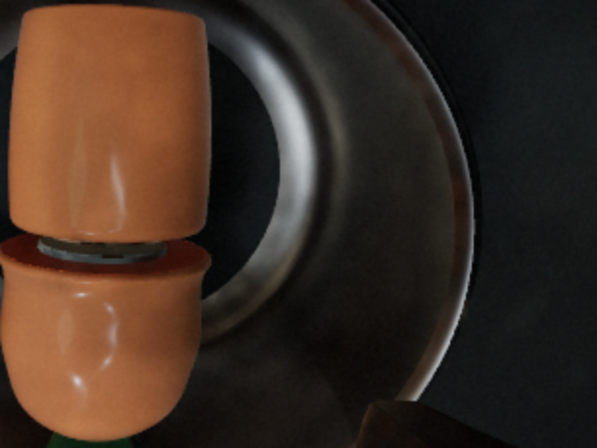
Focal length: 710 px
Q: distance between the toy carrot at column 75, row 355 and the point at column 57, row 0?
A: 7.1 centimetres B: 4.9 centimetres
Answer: A
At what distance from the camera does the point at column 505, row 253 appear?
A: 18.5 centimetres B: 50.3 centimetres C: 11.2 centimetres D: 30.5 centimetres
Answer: A
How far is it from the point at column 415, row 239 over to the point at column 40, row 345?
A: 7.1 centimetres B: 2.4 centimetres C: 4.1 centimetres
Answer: A
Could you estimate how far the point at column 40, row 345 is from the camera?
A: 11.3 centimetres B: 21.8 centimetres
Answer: A
